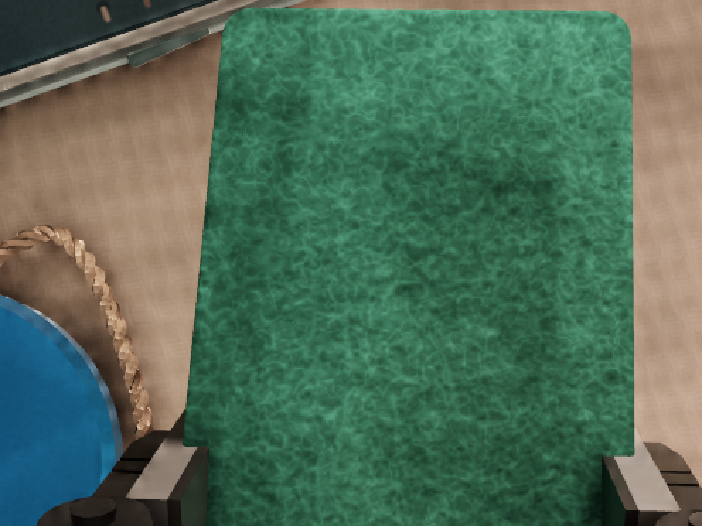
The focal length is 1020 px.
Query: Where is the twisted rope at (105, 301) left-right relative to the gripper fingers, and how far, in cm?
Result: Left 9.0 centimetres.
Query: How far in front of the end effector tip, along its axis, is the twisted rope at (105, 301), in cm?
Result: Around 14.3 centimetres.
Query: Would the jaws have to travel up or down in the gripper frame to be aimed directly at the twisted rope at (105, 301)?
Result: Down.
